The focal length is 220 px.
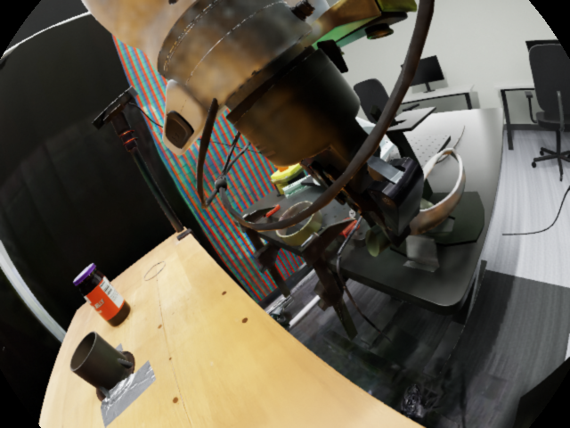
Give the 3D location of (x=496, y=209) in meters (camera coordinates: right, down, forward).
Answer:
(1.555, -0.036, 1.120)

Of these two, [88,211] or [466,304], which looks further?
[88,211]

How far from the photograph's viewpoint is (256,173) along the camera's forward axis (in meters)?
1.22

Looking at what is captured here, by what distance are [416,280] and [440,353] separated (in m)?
0.78

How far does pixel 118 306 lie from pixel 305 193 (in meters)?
0.50

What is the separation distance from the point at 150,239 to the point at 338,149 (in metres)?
0.94

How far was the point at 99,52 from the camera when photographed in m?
0.57

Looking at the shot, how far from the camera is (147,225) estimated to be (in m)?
0.82

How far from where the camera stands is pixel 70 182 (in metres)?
0.57

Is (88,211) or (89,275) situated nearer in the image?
(89,275)

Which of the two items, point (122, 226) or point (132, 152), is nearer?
point (132, 152)

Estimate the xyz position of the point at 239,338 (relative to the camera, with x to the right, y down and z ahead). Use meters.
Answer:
(-0.052, 0.140, 0.222)

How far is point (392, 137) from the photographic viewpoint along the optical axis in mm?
240

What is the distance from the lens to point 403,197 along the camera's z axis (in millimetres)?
102

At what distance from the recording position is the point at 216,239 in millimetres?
1126

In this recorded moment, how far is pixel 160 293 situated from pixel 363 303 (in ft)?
3.56

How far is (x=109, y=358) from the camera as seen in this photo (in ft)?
0.64
